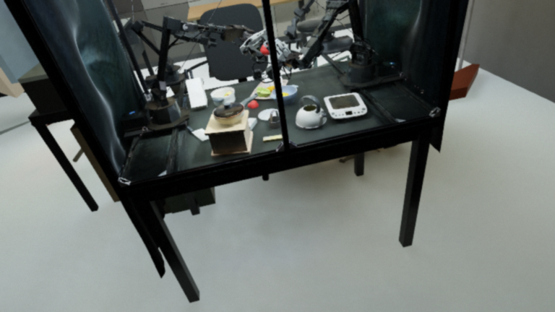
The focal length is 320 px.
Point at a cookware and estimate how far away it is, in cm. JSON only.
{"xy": [218, 113], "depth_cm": 116.6}
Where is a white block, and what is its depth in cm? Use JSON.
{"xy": [196, 101], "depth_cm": 154.2}
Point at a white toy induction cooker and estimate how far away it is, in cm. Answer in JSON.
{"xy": [352, 102], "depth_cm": 135.0}
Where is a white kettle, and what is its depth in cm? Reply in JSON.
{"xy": [317, 118], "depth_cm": 125.9}
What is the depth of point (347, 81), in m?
1.533
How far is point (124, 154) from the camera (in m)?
1.380
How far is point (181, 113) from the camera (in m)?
1.484
